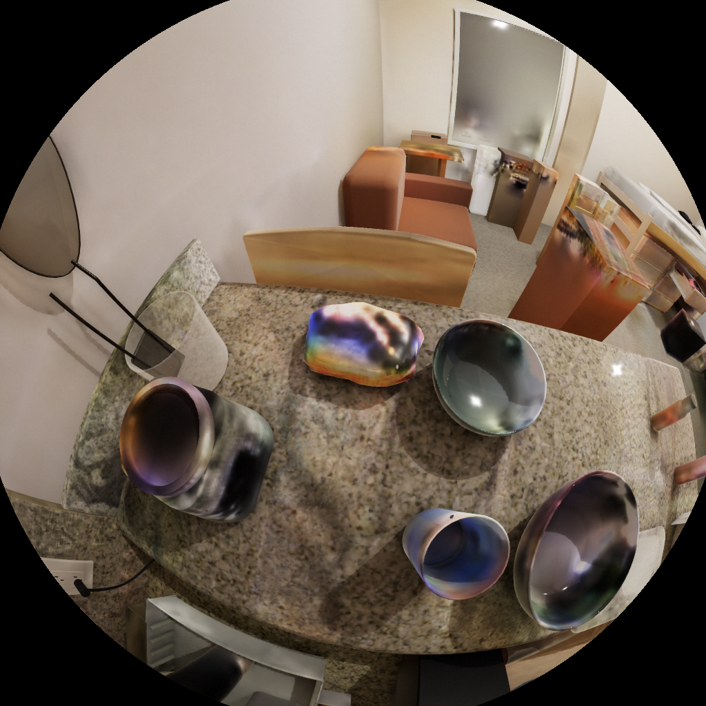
Which is farther from the spot the photo was taken from, the cup at pixel (465,572) or the bowl at pixel (578,521)?
Answer: bowl
The snack bag at pixel (376,335) — how wide is it in reality (inches)? No need to be exact. Just the number.
Answer: 6
Need depth of the snack bag at pixel (376,335) from the camera. Answer in inches. No need to be exact. Just the number.
Answer: 12
